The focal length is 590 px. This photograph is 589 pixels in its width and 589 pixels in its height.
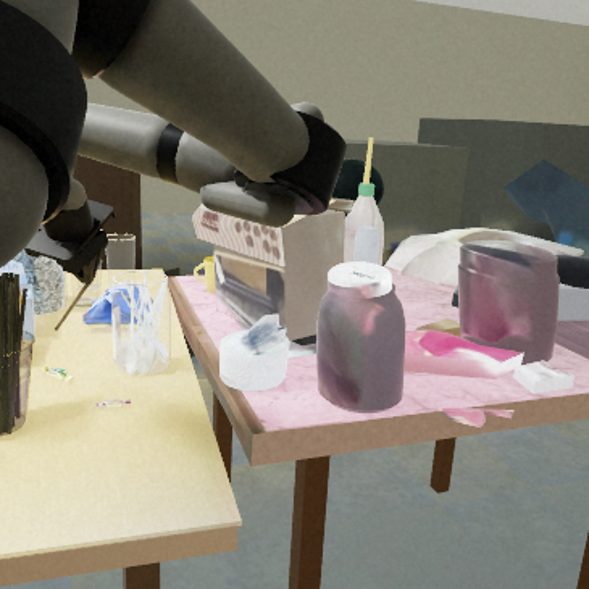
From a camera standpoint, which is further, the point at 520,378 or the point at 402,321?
the point at 520,378

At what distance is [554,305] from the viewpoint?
1078 millimetres

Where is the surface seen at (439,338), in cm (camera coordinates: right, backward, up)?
(26.5, -108.0, -7.9)

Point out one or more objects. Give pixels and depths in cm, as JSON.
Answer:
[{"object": "white tub", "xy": [268, 363], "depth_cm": 93.6}, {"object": "dark purplish pot", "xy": [499, 278], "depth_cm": 105.8}, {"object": "large dark jar", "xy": [368, 330], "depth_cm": 84.9}]

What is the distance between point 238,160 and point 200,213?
70.0cm

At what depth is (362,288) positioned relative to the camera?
84.6cm

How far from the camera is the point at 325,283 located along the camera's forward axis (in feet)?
3.56

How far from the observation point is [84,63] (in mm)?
357

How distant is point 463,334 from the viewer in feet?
3.76

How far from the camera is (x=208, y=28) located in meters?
0.39

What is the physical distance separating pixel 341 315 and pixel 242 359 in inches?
7.02

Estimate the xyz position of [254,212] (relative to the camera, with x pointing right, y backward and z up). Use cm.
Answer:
(-3.5, -51.1, 7.2)

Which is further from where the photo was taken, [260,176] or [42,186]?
[260,176]

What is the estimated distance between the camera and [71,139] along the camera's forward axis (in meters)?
0.26

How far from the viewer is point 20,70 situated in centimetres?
23.9

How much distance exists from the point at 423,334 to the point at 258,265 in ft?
1.08

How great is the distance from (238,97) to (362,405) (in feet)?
1.89

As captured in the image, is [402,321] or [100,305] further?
[100,305]
